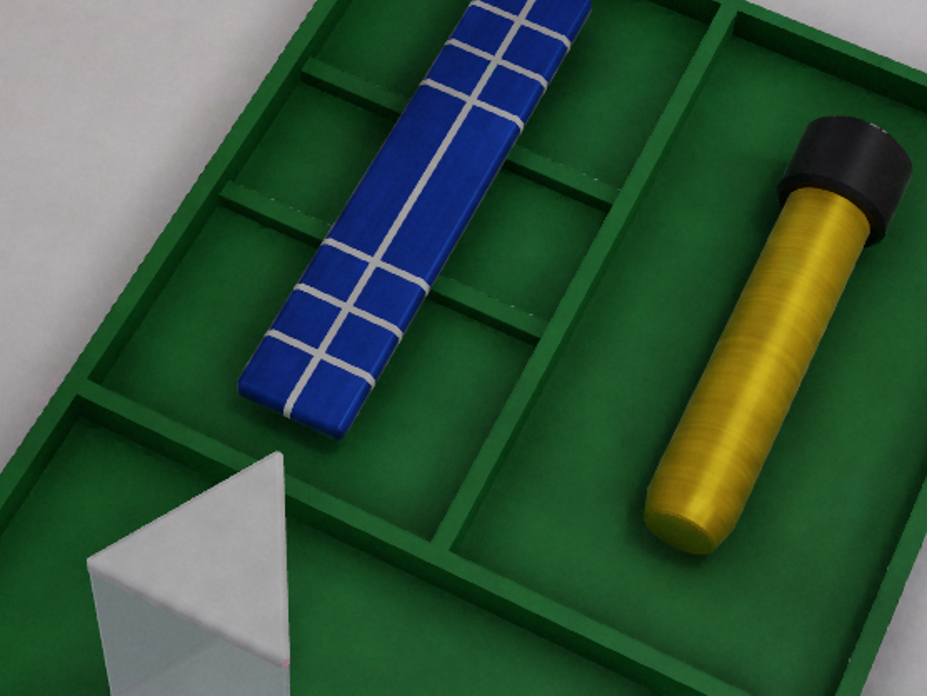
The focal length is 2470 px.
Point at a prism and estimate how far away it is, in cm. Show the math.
Pixel: (170, 588)
Endpoints: (90, 580), (286, 574)
Size in pixels = sqrt((286 - 90)**2 + (580 - 574)**2) = 196 px
Actual size ~ 2.2 cm
Distance from the camera = focal length * actual size / size in pixels = 2470 * 2.2 / 196 = 27.7 cm
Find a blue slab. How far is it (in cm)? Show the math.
Pixel: (315, 376)
Endpoints: (366, 169), (466, 227)
Size in pixels = sqrt((466 - 366)**2 + (227 - 169)**2) = 116 px
Actual size ~ 1.6 cm
Distance from the camera = focal length * actual size / size in pixels = 2470 * 1.6 / 116 = 34.1 cm
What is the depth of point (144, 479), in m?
0.320
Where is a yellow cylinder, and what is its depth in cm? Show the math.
Pixel: (732, 419)
Endpoints: (675, 548), (871, 123)
Size in pixels = sqrt((871 - 675)**2 + (548 - 123)**2) = 468 px
Actual size ~ 6.5 cm
Distance from the camera = focal length * actual size / size in pixels = 2470 * 6.5 / 468 = 34.3 cm
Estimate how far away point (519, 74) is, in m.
0.352
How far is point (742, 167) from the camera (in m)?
0.352
